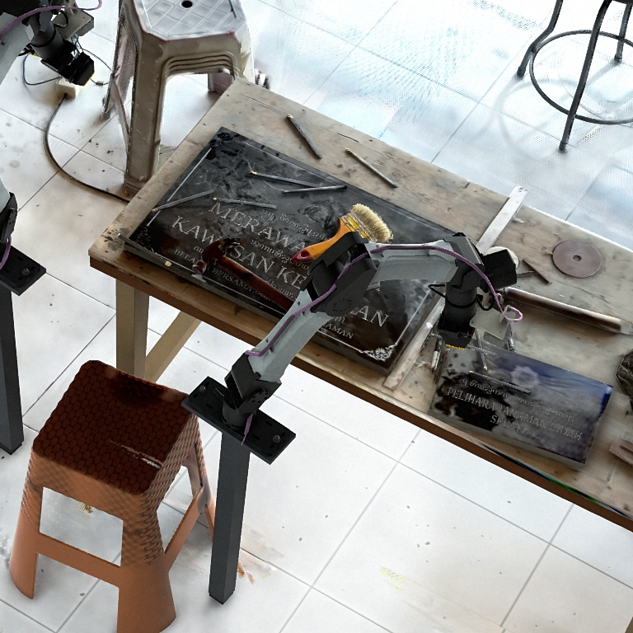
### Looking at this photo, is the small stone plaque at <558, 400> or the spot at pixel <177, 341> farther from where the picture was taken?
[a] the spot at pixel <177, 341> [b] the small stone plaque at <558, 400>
a

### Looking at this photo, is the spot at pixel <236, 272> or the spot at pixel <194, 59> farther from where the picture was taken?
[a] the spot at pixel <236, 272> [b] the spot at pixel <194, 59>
b

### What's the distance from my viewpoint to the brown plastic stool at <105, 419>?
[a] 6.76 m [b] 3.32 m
b

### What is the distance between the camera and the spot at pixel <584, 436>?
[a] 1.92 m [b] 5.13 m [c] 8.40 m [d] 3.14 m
d

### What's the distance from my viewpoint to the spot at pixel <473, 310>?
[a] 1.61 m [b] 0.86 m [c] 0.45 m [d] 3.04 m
d

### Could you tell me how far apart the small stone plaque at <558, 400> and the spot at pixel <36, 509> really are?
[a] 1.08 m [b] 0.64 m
a

